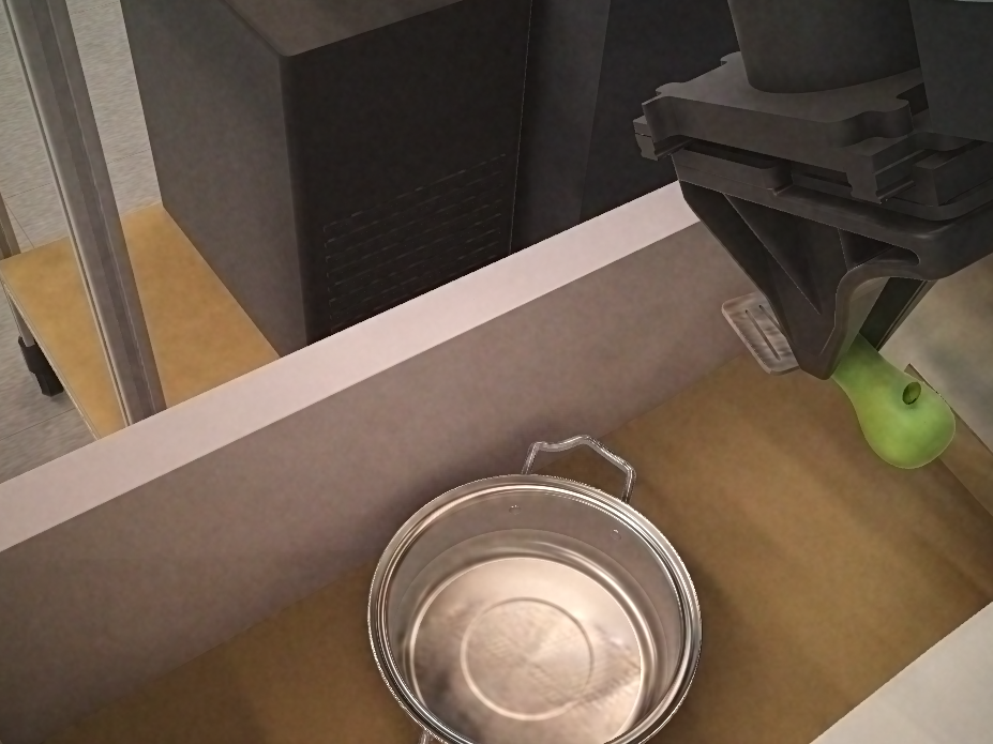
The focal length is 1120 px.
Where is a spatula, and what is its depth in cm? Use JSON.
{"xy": [918, 418], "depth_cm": 30.7}
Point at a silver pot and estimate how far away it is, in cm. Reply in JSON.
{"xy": [515, 561], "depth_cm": 37.5}
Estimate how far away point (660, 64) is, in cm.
64.5
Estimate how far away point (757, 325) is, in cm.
35.9
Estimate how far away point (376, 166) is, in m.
0.634
